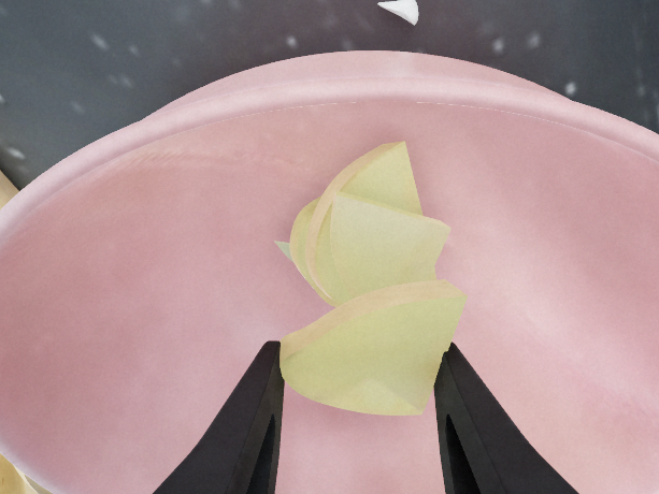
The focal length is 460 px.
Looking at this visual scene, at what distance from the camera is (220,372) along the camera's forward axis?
6.08 inches

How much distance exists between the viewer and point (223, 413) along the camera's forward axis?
0.264ft

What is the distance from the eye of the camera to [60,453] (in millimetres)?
110

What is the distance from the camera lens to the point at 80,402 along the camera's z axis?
11.5cm

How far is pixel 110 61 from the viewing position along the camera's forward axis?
118mm

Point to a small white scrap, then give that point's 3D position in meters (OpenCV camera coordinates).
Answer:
[411,12], at (0.020, -0.056, 0.106)

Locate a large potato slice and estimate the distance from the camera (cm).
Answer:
(377, 356), 10.0 cm

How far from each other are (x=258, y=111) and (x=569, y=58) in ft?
0.331

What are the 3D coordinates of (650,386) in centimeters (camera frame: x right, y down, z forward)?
(7.7, 3.3, 10.8)

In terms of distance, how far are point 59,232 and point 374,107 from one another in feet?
0.234

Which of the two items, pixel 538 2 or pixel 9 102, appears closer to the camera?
pixel 538 2

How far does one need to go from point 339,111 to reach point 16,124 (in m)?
0.092

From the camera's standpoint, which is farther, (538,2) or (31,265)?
(538,2)

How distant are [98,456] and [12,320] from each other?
5.1cm

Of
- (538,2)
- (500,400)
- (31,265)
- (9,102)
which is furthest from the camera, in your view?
(500,400)

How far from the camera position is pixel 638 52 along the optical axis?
112 millimetres

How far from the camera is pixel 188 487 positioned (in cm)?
6.6

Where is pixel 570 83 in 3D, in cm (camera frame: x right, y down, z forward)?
(6.4, -4.4, 11.7)

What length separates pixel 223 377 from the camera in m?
0.155
